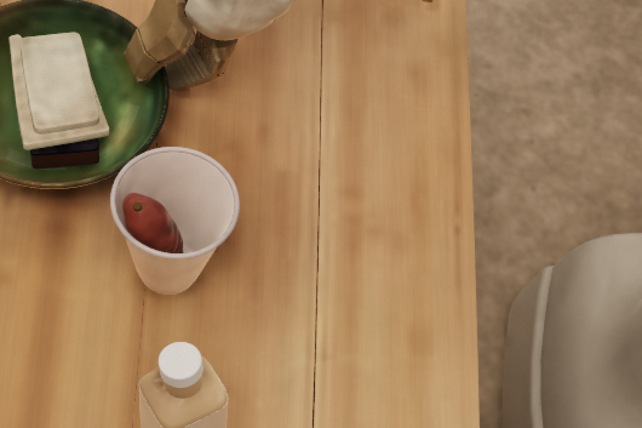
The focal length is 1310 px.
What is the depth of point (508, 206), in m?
1.794
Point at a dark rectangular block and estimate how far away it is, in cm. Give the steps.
Position in the image: (80, 149)
Edges: (31, 162), (99, 150)
Apparent span = √((99 - 31)² + (162 - 150)²) = 69 px
Physical span ≈ 6.1 cm
Depth = focal length · physical span / apparent span = 1310 · 6.1 / 69 = 115.8 cm
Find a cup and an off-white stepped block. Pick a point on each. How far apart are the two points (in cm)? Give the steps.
Cup: at (185, 194), depth ≈ 112.2 cm
Off-white stepped block: at (59, 96), depth ≈ 114.8 cm
Gap across the image ≈ 14.4 cm
Depth gap = 114.8 - 112.2 = 2.6 cm
Total distance = √(gap across the image² + depth gap²) = √(14.4² + 2.6²) = 14.6 cm
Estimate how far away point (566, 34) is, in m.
1.945
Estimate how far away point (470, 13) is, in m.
1.934
